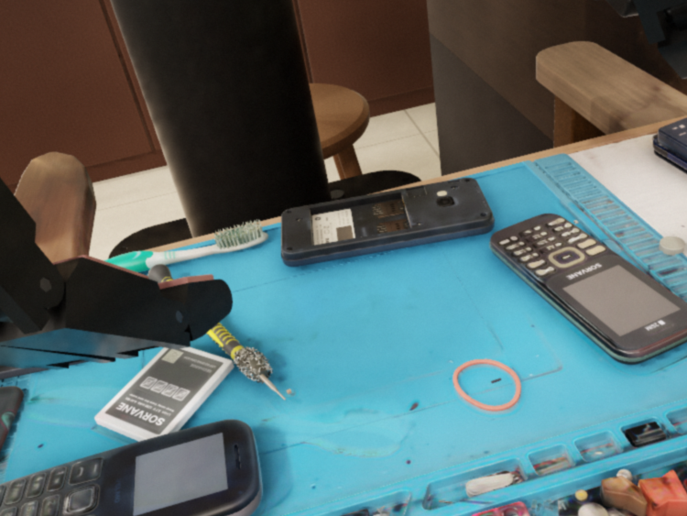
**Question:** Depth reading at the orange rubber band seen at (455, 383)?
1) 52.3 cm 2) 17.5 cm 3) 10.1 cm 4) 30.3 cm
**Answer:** 4)

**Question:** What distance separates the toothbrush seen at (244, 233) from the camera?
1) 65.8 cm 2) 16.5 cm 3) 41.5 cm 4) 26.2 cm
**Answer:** 3)

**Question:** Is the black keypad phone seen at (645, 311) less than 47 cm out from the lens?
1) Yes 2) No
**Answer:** 1)

